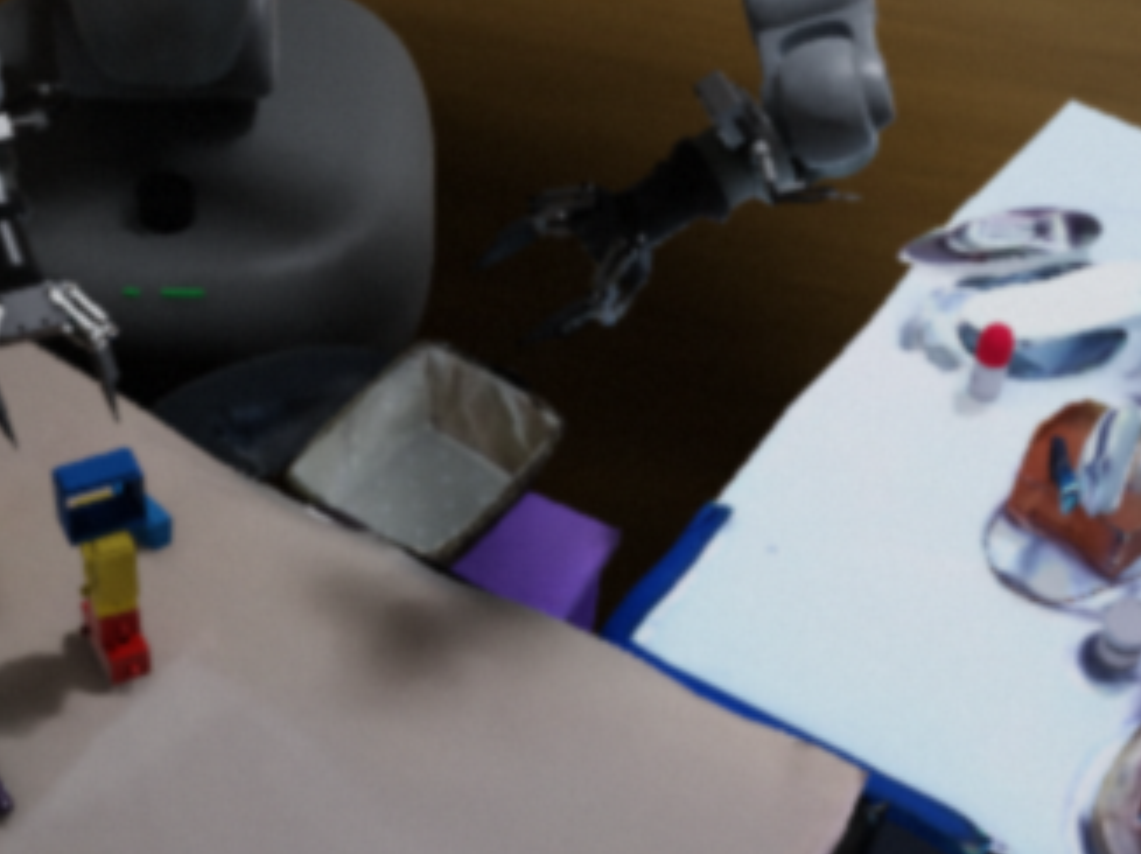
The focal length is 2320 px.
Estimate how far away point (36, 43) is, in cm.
251.5
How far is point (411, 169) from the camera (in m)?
2.459
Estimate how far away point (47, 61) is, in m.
2.496
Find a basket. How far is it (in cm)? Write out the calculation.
Position in the image: (460, 435)
Edges: (360, 392), (496, 528)
Apparent size = sqrt((496 - 360)^2 + (528 - 392)^2) = 192 px
Physical size: about 18.8 cm
Distance = focal length * physical size / apparent size = 2320 * 18.8 / 192 = 227.2 cm
